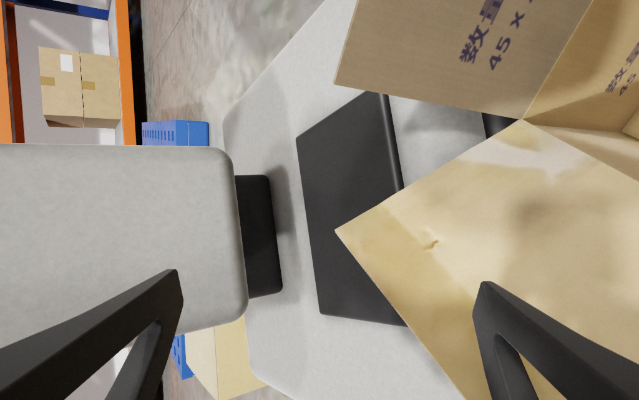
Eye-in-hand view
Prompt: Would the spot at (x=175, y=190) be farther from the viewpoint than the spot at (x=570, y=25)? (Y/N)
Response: Y

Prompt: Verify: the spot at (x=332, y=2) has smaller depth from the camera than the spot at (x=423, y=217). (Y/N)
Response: N

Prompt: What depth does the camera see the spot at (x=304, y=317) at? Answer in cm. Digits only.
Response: 44.7

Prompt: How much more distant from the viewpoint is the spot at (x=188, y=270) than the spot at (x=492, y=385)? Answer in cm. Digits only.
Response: 22.1

